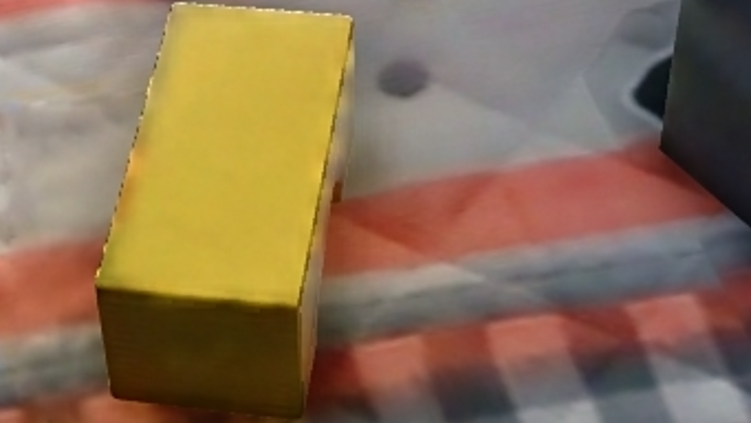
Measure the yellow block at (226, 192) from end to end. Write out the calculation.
Real size: about 6.4 cm
Opposite edges: (188, 407), (260, 8)
Size in pixels = sqrt((260 - 188)^2 + (407 - 8)^2) = 405 px
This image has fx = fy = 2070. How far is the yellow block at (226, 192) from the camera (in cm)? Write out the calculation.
Distance = focal length * real size / size in pixels = 2070 * 6.4 / 405 = 32.7 cm
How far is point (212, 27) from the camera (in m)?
0.322
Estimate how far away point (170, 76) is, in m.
0.315
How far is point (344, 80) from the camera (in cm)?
31.5
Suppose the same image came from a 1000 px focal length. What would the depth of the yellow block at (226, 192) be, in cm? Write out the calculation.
Distance = focal length * real size / size in pixels = 1000 * 6.4 / 405 = 15.8 cm
